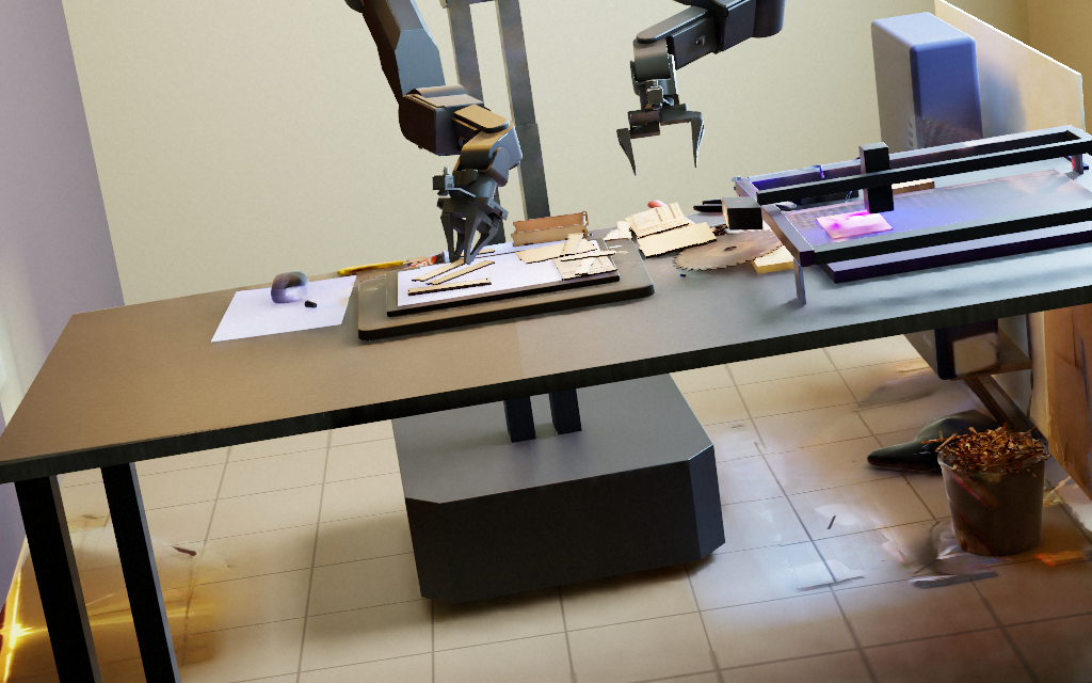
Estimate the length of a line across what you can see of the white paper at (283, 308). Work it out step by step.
Physical span ≈ 21.1 cm
Opposite edges: (222, 317), (348, 299)
Apparent span = √((348 - 222)² + (317 - 299)²) = 127 px
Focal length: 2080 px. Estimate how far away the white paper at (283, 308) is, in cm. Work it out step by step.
Distance from the camera = focal length · physical span / apparent span = 2080 · 21.1 / 127 = 345.6 cm
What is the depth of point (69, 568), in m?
2.995
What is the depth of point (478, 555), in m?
3.974
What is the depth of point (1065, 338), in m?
3.907
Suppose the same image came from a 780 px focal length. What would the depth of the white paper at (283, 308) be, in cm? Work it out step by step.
Distance from the camera = focal length · physical span / apparent span = 780 · 21.1 / 127 = 129.6 cm
